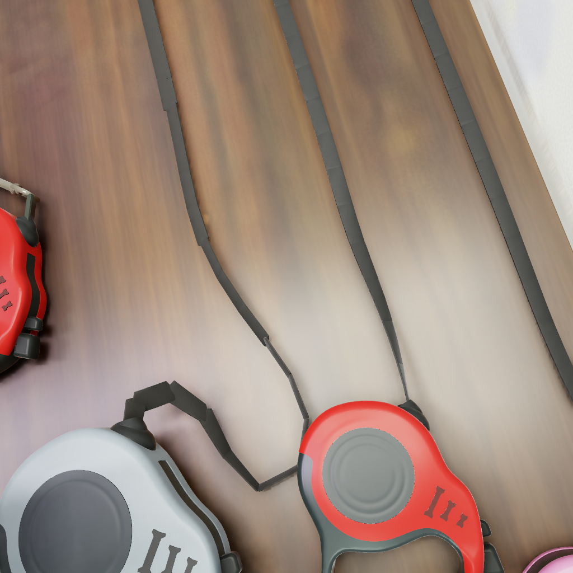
distance camera to the spot at pixel <296, 76> = 38.9 centimeters
the red retractable leash @ <362, 498> depth (from camera) = 28.5 centimeters
camera range to the spot at pixel <135, 249> = 37.7 centimeters
sensor-to-spot at pixel <89, 211> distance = 38.9 centimeters
est. distance the red retractable leash @ <362, 498> to the spot at pixel <135, 249> = 21.0 centimeters
the spot at pixel <564, 268> distance from viewpoint = 32.9 centimeters
the spot at pixel <313, 449> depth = 29.5 centimeters
